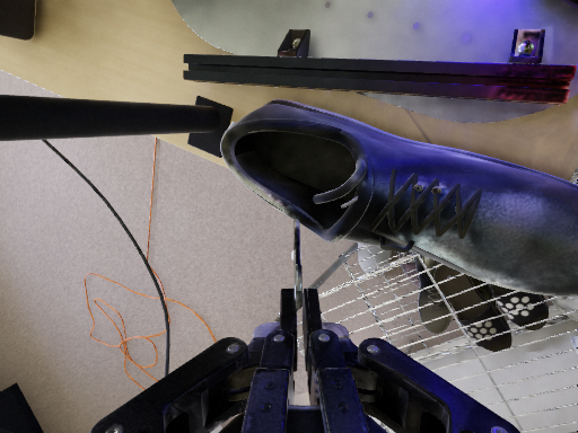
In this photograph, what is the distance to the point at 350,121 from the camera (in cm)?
32.6

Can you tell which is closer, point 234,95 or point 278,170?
point 278,170

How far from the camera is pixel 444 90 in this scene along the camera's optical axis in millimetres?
290

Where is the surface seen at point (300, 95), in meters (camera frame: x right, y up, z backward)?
(0.012, 0.118, -0.371)

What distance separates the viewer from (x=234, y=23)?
0.378 metres

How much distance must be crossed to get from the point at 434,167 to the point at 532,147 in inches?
3.71

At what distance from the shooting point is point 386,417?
14.2cm

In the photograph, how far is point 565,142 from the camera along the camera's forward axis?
291 millimetres

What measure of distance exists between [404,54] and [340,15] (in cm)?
6.8

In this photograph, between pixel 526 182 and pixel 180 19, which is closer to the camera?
pixel 526 182

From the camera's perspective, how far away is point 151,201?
1746 millimetres

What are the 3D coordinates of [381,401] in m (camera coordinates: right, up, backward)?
(0.036, -0.072, -0.147)

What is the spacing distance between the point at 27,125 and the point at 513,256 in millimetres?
327

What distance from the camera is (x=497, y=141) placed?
12.18 inches

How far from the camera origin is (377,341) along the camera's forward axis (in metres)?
0.149

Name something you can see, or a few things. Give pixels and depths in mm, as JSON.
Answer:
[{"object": "shoes", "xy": [358, 188], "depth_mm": 260}, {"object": "wire rack", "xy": [320, 282], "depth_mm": 1024}]

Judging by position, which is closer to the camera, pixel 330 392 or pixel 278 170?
pixel 330 392

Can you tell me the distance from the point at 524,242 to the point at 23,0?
608 millimetres
